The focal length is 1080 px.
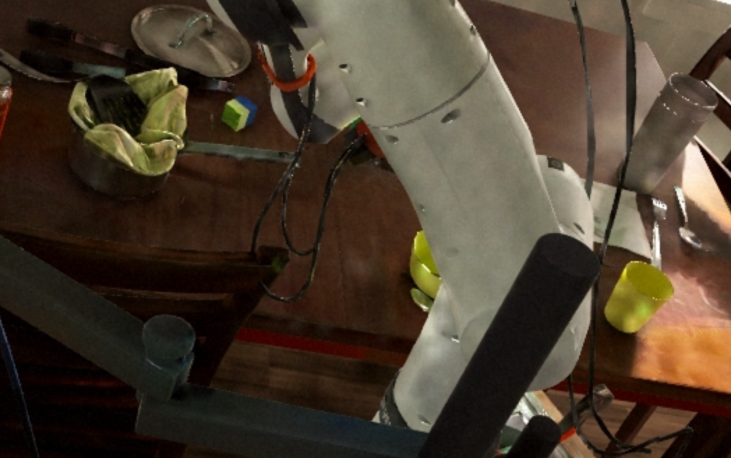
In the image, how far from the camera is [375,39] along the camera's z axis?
775mm

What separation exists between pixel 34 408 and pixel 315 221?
1.545 feet

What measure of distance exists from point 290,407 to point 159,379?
8.0 centimetres

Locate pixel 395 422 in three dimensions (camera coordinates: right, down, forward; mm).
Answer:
(29, 185, 1024)

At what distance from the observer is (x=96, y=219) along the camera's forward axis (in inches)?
53.70

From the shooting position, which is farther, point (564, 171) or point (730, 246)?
point (730, 246)

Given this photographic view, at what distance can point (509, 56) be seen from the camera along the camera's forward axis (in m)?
2.070

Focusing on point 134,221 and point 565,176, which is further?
point 134,221

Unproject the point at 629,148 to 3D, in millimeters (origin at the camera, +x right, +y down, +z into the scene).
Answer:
(239, -72, 976)

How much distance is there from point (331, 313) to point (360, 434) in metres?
0.768

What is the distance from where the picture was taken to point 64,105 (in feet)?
4.952

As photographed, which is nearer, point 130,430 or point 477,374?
point 477,374

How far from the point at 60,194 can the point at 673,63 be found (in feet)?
7.088

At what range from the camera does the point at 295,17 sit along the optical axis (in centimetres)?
82.8

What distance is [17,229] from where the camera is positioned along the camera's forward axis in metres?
1.056

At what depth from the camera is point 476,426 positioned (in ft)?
1.887

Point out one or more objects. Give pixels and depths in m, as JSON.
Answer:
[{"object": "black utensils", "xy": [59, 31], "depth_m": 1.607}, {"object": "tall grey cup", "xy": [641, 178], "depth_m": 1.836}, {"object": "yellow cup", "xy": [638, 307], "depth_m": 1.517}]

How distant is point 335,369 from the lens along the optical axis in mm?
2378
